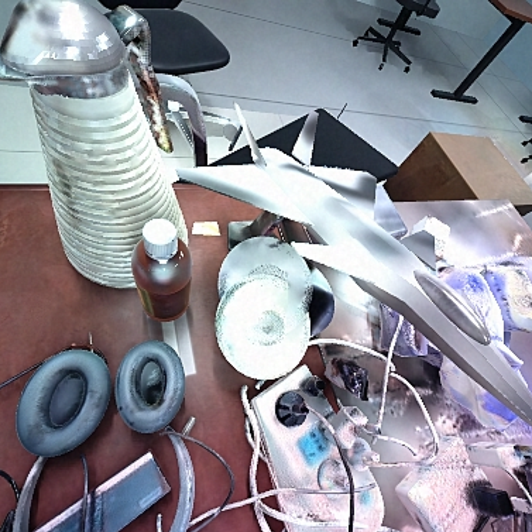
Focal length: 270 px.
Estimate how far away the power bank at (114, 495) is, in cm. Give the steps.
Physical size ≈ 4.6 cm
Edges: (103, 481), (133, 520)
Size in pixels = √((133 - 103)² + (520 - 481)²) = 49 px
Distance from the camera = focal length · physical size / size in pixels = 270 · 4.6 / 49 = 25.3 cm
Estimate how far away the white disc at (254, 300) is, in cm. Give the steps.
Physical size ≈ 13.5 cm
Edges: (218, 272), (308, 342)
Size in pixels = √((308 - 218)² + (342 - 272)²) = 114 px
Distance from the camera = focal length · physical size / size in pixels = 270 · 13.5 / 114 = 32.0 cm
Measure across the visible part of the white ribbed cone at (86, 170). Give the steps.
Physical size ≈ 24.5 cm
Edges: (62, 46), (110, 286)
Size in pixels = √((110 - 62)² + (286 - 46)²) = 245 px
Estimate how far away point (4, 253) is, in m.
0.349
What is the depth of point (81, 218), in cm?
27.6
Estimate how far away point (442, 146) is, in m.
1.013
